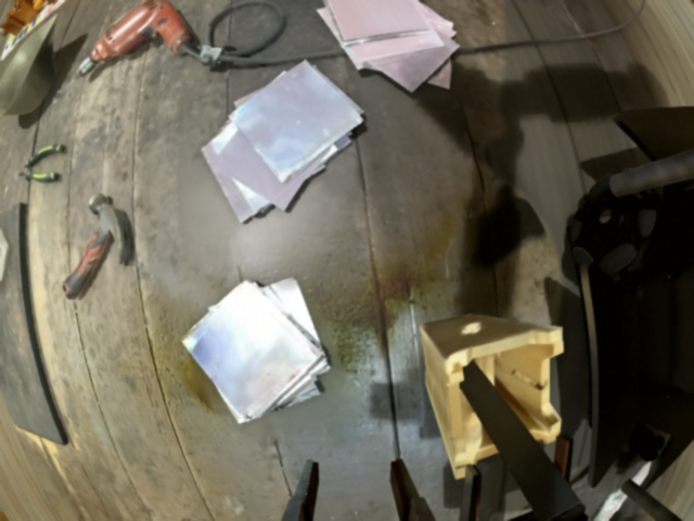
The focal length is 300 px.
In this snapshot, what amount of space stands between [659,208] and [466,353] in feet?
0.845

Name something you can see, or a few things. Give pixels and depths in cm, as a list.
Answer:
- light tan box [446,340]: 22.5 cm
- dark grey board [40,399]: 33.1 cm
- long flat bar [549,503]: 11.9 cm

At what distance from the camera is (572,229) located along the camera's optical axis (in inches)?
11.92

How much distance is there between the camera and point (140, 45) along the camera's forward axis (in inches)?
12.88

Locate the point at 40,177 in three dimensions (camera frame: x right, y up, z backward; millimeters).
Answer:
(-561, 152, -332)

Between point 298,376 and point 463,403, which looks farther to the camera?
point 298,376

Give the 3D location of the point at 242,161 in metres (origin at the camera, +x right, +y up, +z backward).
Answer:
(-0.123, 0.117, -0.328)

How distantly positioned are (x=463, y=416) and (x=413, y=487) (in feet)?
0.494

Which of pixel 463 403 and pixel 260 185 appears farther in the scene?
pixel 260 185

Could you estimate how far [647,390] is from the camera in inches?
7.54

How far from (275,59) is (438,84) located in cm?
21.5

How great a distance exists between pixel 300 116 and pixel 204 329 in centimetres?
27.3

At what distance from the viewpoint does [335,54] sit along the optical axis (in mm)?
335

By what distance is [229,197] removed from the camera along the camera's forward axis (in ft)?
1.096

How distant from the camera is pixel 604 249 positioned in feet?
0.775

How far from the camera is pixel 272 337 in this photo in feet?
1.054

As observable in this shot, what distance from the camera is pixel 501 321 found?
0.815ft

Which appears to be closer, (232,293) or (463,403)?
(463,403)
